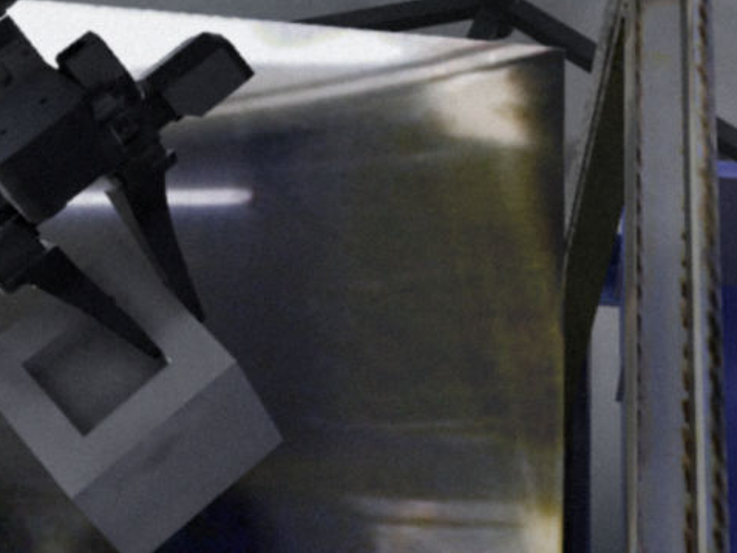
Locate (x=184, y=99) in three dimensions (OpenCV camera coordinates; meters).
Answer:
(-0.078, -0.075, 0.718)

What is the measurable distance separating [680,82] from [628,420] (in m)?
0.209

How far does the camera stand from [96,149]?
661 millimetres

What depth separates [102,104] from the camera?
2.165ft

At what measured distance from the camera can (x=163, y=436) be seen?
731mm

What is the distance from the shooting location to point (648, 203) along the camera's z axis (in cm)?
95.2

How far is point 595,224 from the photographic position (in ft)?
4.039

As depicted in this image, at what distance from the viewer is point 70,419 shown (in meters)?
0.754

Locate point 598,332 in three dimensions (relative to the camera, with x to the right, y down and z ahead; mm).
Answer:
(256, 63, 1885)

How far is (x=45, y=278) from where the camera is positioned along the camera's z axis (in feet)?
2.343

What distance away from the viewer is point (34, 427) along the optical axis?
29.01 inches

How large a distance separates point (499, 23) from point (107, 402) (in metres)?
1.276

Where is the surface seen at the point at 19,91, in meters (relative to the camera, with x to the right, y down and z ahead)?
(-0.142, -0.075, 0.689)

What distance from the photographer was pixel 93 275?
770 millimetres
